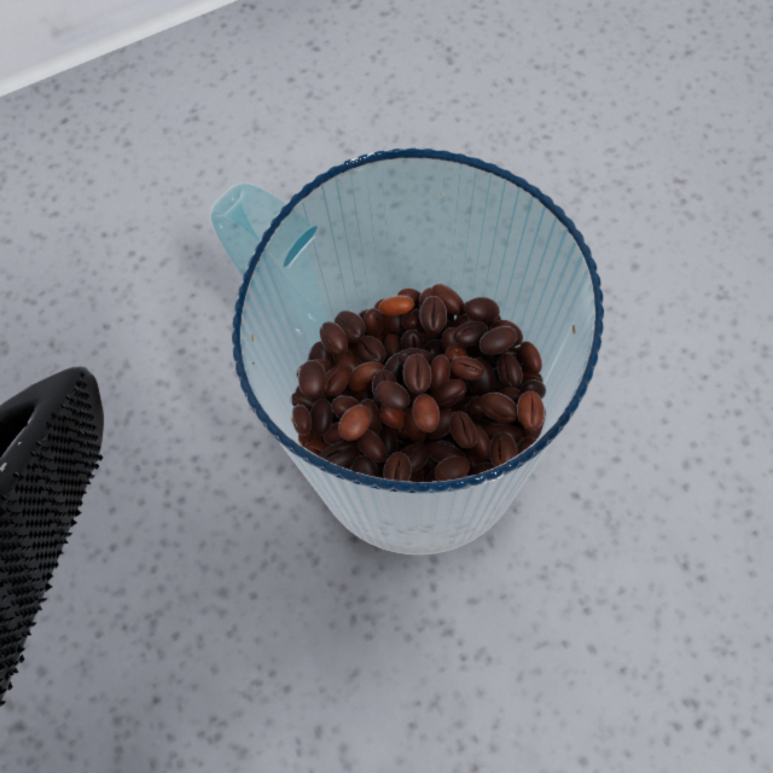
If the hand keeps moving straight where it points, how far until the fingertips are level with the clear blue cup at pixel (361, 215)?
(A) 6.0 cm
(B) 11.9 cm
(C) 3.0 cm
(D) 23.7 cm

(B) 11.9 cm

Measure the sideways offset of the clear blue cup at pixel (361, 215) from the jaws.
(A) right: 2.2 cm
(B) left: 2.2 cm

(B) left: 2.2 cm

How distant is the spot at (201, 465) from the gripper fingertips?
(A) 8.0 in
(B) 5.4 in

(A) 8.0 in

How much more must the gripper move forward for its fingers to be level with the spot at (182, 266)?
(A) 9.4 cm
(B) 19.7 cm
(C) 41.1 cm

(B) 19.7 cm

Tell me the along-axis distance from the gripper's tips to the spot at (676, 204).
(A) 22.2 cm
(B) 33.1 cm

(A) 22.2 cm

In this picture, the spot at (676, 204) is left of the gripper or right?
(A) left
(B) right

(B) right

